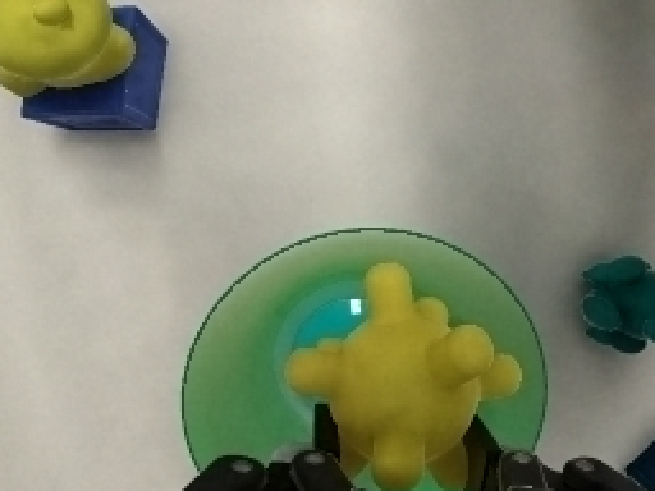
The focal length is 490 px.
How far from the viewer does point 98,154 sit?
0.836 ft

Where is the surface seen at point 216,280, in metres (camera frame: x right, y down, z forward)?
(-0.060, 0.018, 0.263)

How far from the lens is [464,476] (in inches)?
5.43

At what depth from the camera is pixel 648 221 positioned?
0.878 ft

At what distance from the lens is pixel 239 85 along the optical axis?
10.02 inches

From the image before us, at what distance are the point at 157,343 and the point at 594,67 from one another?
0.307 metres

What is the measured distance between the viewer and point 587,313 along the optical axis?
0.831 feet

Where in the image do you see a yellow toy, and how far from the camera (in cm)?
[80,44], 13.8 cm

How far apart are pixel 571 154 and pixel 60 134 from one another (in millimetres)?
294

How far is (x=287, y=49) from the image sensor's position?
0.833ft

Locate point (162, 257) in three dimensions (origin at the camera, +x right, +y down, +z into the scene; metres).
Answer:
(-0.090, 0.005, 0.261)

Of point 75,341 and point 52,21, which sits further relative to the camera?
point 75,341

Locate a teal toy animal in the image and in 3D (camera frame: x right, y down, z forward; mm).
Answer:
(646, 295), at (170, 20, 226)

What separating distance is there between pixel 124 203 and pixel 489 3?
236 millimetres

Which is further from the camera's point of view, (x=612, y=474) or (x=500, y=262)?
(x=500, y=262)

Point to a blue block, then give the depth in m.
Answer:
(136, 111), 0.221 m

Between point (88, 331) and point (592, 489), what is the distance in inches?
10.38

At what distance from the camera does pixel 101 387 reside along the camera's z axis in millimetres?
265

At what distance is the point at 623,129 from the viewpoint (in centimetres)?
26.2
